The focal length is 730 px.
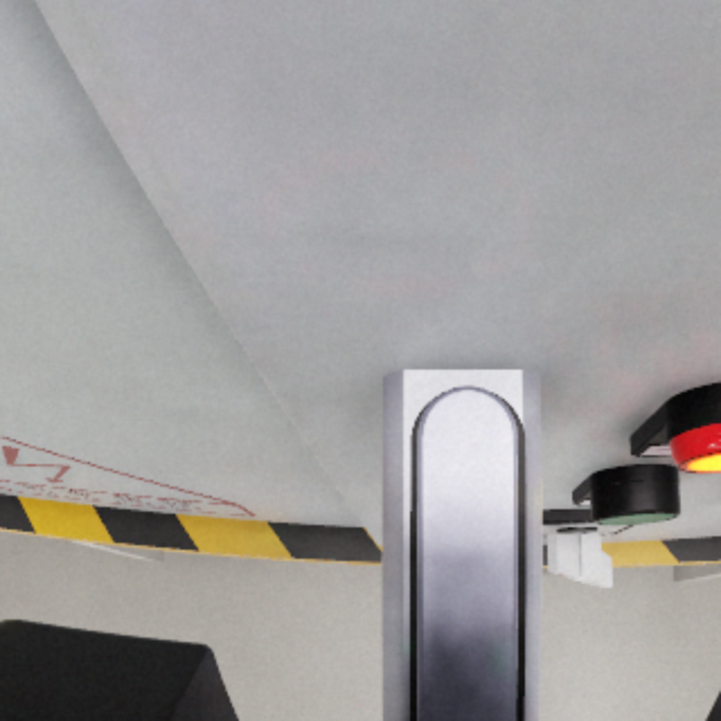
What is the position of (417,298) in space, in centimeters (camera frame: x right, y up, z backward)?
(0.8, 0.9, -10.2)

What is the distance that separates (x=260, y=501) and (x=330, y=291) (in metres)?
0.290

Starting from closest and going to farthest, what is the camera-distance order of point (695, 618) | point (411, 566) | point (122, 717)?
point (122, 717) → point (411, 566) → point (695, 618)

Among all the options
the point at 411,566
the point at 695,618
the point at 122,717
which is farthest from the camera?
the point at 695,618

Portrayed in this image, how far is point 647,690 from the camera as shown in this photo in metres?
1.053

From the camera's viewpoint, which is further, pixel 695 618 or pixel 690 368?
pixel 695 618

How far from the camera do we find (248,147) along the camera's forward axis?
7.0 cm

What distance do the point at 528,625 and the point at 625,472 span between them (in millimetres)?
100

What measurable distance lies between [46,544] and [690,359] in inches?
52.24

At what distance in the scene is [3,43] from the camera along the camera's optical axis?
0.070 meters

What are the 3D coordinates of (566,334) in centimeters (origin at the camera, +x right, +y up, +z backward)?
(3.3, 0.4, -11.3)

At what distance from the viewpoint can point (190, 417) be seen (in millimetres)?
219

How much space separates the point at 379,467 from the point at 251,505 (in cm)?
19.8

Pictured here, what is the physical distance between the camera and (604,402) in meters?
0.147

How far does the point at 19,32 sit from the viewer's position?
0.068m

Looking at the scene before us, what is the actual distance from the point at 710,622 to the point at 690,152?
1.248m

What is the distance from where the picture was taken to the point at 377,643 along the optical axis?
112.8cm

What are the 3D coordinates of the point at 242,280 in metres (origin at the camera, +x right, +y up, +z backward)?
(-0.016, 0.011, -0.099)

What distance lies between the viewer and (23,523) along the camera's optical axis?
1.572 ft

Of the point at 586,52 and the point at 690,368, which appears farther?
the point at 690,368

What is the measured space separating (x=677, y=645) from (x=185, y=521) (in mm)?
957

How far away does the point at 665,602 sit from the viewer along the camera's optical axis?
3.611ft
